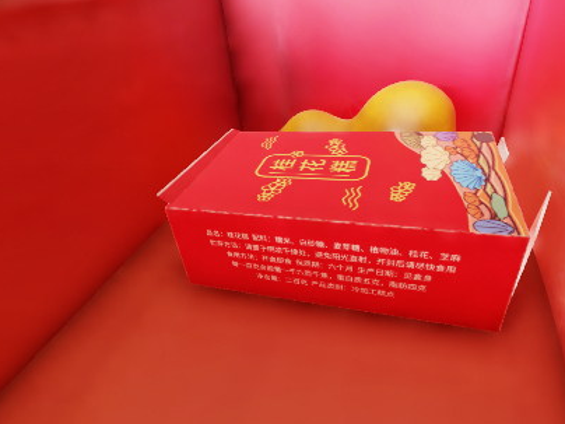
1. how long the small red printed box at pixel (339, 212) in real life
roughly 126 mm
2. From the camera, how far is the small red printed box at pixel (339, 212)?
roughly 125 mm
